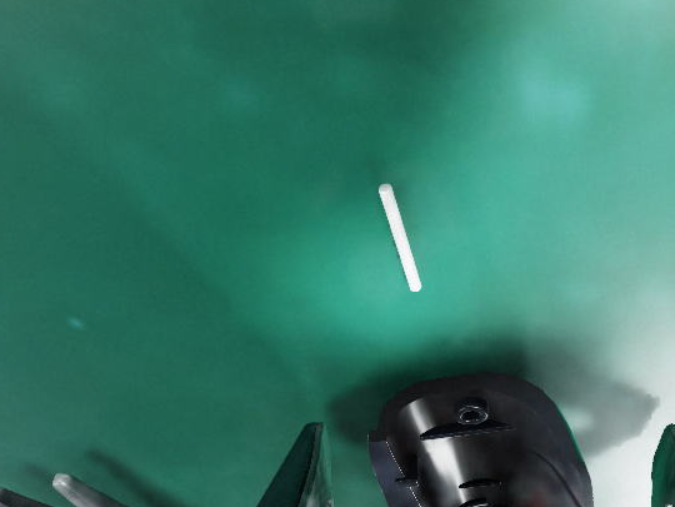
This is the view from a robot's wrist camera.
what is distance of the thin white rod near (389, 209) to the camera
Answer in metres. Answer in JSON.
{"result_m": 0.074}
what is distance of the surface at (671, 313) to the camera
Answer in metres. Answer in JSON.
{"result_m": 0.087}
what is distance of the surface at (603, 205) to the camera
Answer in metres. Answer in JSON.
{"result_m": 0.073}
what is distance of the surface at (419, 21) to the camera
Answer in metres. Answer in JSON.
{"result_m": 0.058}
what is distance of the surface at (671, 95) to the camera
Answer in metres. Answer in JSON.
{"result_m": 0.060}
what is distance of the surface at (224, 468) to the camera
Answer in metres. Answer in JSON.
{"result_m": 0.132}
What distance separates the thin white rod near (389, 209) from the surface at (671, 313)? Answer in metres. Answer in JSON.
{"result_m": 0.050}
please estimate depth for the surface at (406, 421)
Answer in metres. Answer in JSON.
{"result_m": 0.103}
